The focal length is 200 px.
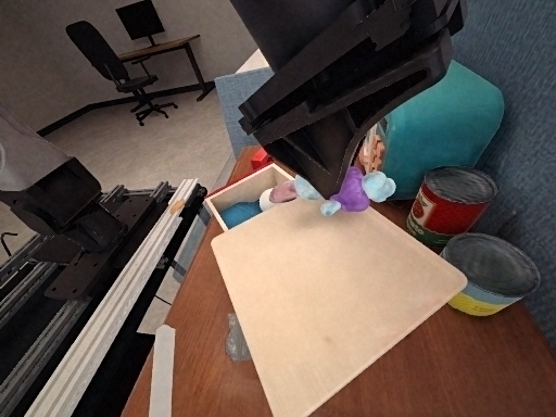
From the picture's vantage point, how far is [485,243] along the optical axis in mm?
198

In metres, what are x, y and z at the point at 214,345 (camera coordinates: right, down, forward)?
(-0.071, 0.154, 0.228)

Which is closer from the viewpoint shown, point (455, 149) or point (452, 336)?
point (452, 336)

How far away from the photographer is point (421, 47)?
69 mm

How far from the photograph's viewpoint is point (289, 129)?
113mm

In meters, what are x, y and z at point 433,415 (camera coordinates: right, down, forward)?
(0.126, 0.167, 0.164)

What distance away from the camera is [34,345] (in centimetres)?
26.2

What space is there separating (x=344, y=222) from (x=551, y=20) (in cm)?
24.4

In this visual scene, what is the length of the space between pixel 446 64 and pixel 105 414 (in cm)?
61.5

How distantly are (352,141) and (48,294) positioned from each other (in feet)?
1.443

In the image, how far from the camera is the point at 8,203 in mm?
244

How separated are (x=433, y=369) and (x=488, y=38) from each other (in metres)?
0.366

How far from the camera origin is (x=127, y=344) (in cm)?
28.4

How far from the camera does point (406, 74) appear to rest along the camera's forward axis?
0.068 metres

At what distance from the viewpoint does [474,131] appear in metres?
0.216

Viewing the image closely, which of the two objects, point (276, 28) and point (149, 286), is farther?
point (149, 286)

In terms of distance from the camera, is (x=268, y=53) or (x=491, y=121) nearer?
(x=268, y=53)
